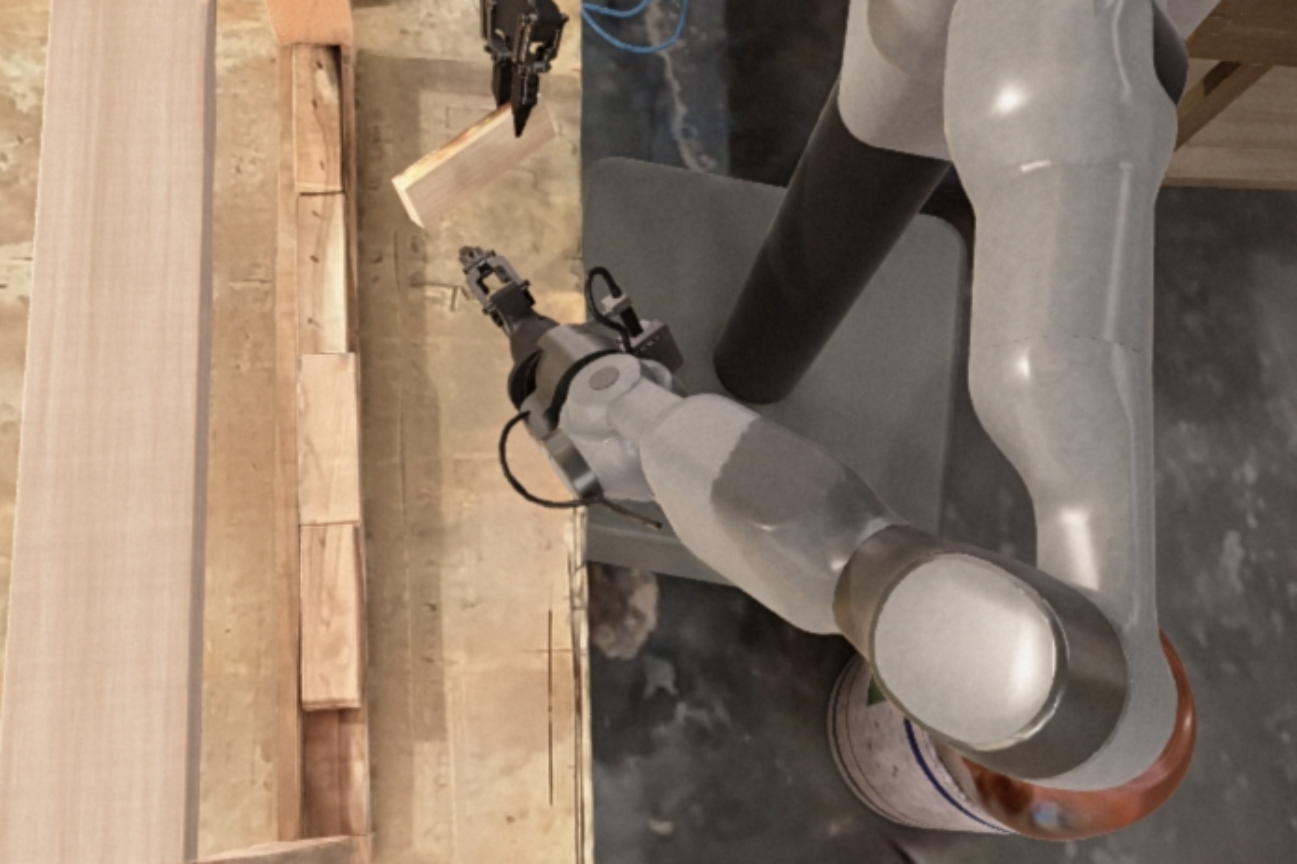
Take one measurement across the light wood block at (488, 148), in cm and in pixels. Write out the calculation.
Actual size ≈ 16.0 cm
Opposite edges: (405, 206), (546, 108)
Size in the image = √((546 - 405)² + (206 - 108)²) = 172 px
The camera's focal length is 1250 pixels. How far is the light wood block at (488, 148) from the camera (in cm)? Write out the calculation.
Distance = focal length × actual size / size in the image = 1250 × 16.0 / 172 = 116.3 cm
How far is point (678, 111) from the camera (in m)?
2.158
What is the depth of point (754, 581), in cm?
72.5
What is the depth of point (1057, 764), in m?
0.544
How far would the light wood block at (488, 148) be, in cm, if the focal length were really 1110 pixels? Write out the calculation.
Distance = focal length × actual size / size in the image = 1110 × 16.0 / 172 = 103.3 cm
